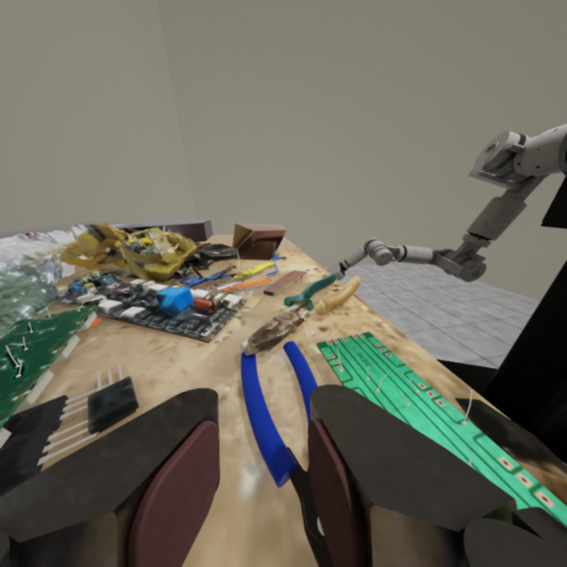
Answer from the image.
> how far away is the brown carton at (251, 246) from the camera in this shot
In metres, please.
0.372
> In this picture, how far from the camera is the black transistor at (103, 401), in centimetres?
10.6
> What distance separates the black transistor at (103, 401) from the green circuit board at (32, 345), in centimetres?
8.2
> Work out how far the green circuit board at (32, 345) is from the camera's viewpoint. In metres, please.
0.130
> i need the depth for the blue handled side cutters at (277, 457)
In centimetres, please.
8.2
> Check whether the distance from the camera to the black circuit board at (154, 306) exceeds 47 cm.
No
